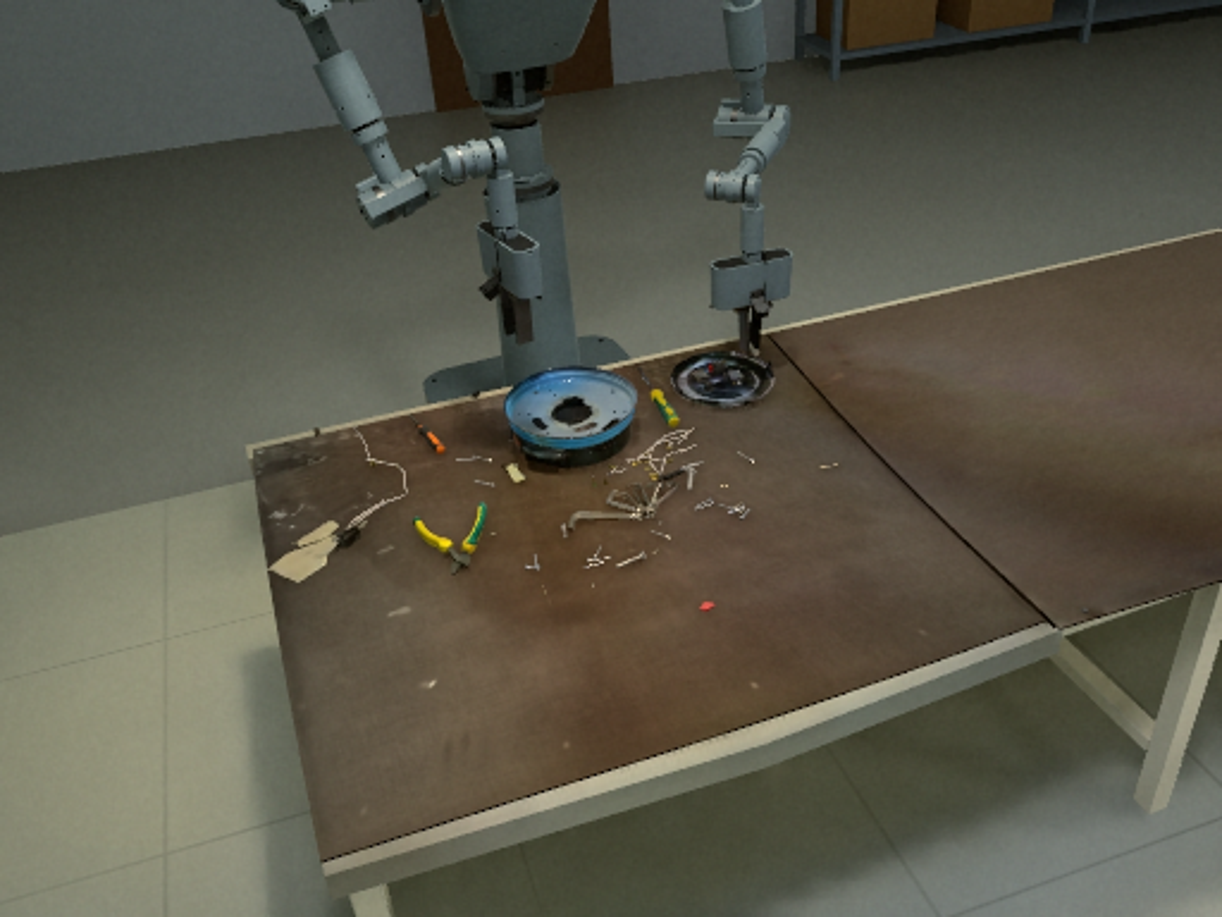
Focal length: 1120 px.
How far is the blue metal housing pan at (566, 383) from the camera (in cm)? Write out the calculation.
Physical size ≈ 23.6 cm
Opposite edges: (504, 407), (634, 407)
Size in the image = 634 - 504 = 130 px
Distance = focal length × physical size / size in the image = 1120 × 23.6 / 130 = 203.3 cm
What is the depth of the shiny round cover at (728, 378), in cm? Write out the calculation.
Physical size ≈ 19.6 cm
Opposite edges: (671, 378), (772, 378)
Size in the image = 772 - 671 = 101 px
Distance = focal length × physical size / size in the image = 1120 × 19.6 / 101 = 217.3 cm
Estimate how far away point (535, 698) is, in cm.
150.5
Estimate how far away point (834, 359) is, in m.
2.22
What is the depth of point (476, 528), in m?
1.80
